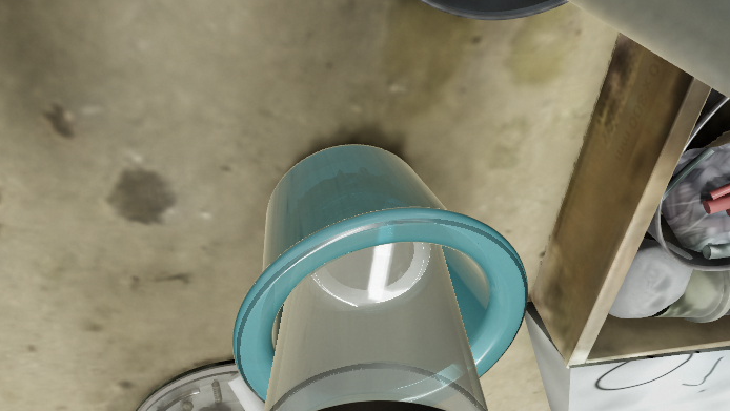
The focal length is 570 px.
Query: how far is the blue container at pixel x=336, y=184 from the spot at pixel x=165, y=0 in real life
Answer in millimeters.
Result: 67 millimeters.
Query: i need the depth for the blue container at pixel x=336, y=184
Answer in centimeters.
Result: 16.2 centimeters.
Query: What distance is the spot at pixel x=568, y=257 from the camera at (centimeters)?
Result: 22.3 centimeters.
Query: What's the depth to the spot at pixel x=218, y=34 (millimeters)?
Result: 160 millimeters.
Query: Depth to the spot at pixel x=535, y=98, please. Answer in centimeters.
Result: 19.7 centimeters.
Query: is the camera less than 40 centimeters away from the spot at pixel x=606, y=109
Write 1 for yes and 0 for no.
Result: 1
